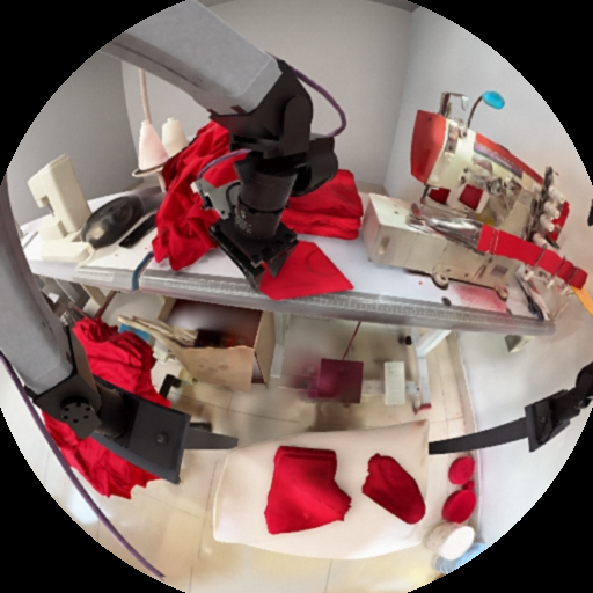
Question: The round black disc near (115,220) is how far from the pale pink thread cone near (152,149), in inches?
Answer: approximately 8.7 in

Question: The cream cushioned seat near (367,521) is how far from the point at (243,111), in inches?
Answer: approximately 27.9 in

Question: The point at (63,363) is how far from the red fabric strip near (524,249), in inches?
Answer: approximately 26.7 in

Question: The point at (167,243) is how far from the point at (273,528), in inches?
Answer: approximately 24.9 in

